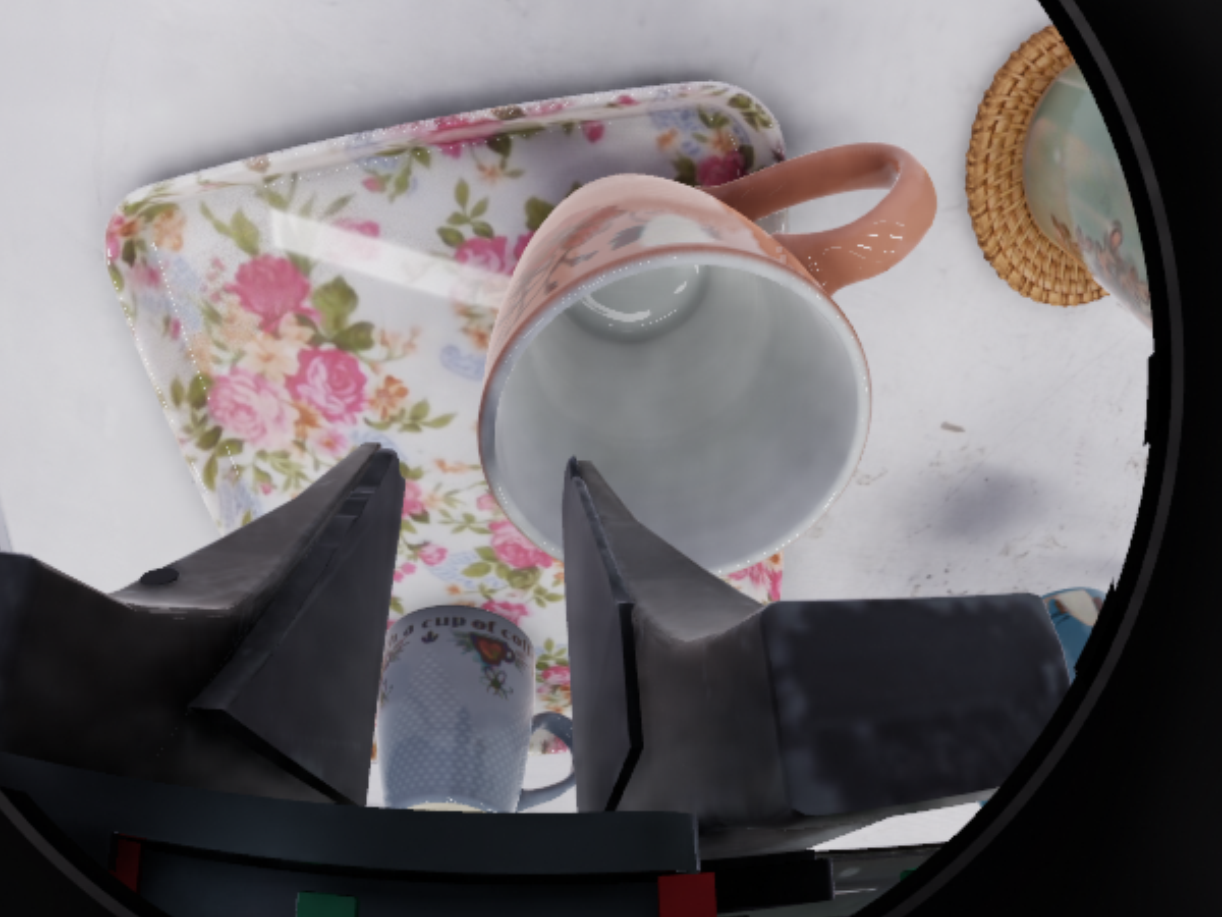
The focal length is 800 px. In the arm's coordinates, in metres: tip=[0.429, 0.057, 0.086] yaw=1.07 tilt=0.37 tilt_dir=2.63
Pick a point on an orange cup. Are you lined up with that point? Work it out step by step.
Orange cup: at (744, 404)
Going straight down, the gripper lands at: (482, 420)
Offset right in the image ≈ 0.068 m
Offset up in the image ≈ -0.024 m (measured parallel to the ground, though from here the point appears above the landing spot)
Image right, in the arm's axes = (cos(yaw), sin(yaw)) = (cos(1.07), sin(1.07)) = (0.480, 0.877)
Image up, in the arm's axes = (-sin(yaw), cos(yaw)) = (-0.877, 0.480)
Move = offset right × image right + offset up × image up = 0.068 × (0.480, 0.877) + (-0.024) × (-0.877, 0.480) = (0.054, 0.048) m
New position = tip + move = (0.429, 0.057) + (0.054, 0.048) = (0.483, 0.105) m
Length of the move = √(0.054² + 0.048²) = 0.072 m
Lined up (within 0.02 m)? 0.072 ≥ 0.02, so no
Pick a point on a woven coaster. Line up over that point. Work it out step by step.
Woven coaster: at (998, 231)
Going straight down, the gripper lands at: (482, 420)
Offset right in the image ≈ 0.170 m
Offset up in the image ≈ 0.014 m
Image right, in the arm's axes = (cos(yaw), sin(yaw)) = (cos(1.07), sin(1.07)) = (0.480, 0.877)
Image up, in the arm's axes = (-sin(yaw), cos(yaw)) = (-0.877, 0.480)
Move = offset right × image right + offset up × image up = 0.170 × (0.480, 0.877) + 0.014 × (-0.877, 0.480) = (0.069, 0.156) m
New position = tip + move = (0.429, 0.057) + (0.069, 0.156) = (0.498, 0.213) m
Length of the move = √(0.069² + 0.156²) = 0.171 m
Lined up already (within 0.02 m)? 0.171 ≥ 0.02, so no
